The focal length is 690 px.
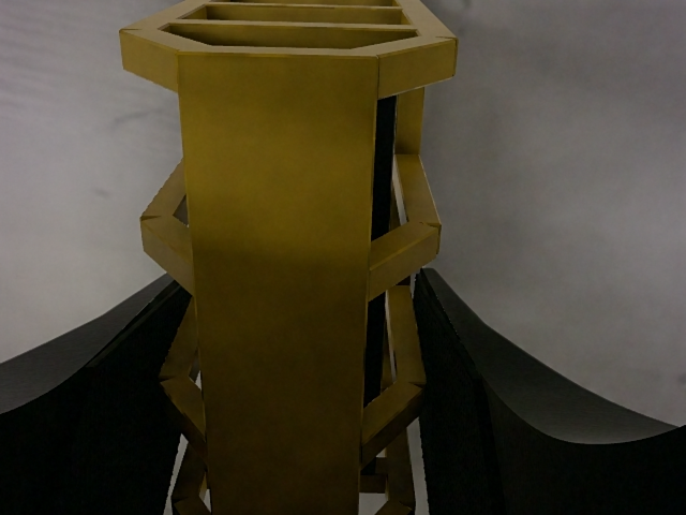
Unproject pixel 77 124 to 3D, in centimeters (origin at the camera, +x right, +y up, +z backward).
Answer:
(-6.2, 3.1, -16.2)

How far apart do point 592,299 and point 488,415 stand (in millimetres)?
107

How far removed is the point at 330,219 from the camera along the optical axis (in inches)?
3.24

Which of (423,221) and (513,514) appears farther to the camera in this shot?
(423,221)

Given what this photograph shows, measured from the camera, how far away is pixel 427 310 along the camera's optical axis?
12.4 cm

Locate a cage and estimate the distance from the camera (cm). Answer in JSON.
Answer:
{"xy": [316, 208], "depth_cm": 8.2}

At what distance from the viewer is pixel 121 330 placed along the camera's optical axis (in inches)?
4.06

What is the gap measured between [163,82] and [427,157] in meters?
0.094

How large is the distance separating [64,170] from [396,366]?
0.326 feet

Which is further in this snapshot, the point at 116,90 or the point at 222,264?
the point at 116,90

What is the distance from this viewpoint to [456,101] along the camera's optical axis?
159mm

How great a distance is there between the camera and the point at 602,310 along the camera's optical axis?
0.600 feet

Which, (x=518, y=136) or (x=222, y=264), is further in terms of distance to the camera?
(x=518, y=136)

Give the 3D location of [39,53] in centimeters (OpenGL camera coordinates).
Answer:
(-6.8, 4.6, -15.5)

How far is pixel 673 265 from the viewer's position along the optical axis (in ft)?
0.581

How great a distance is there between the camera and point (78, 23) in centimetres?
15.2

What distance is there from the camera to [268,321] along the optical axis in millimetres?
88

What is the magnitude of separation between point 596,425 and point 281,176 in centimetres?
4.3
